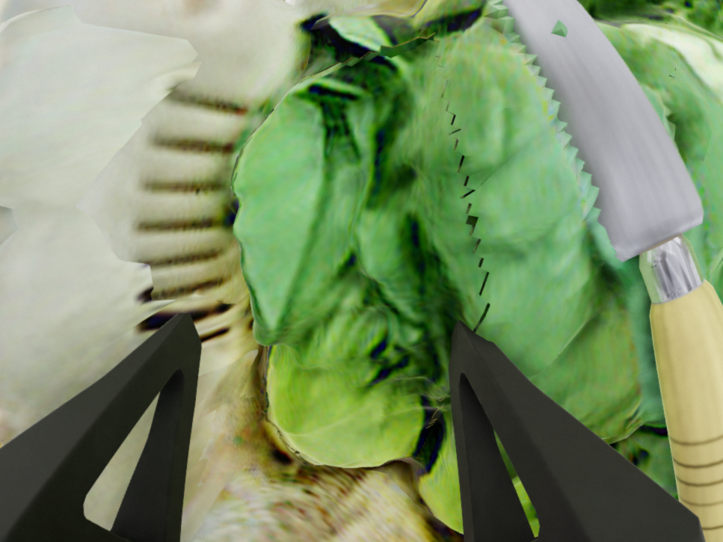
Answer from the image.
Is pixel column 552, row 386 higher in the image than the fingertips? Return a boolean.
False
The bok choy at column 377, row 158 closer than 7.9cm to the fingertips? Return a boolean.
True
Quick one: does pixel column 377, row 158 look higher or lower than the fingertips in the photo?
Higher
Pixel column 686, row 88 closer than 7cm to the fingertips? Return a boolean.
False
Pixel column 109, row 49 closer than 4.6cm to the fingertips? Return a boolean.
False
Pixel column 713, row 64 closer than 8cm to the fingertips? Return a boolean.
False
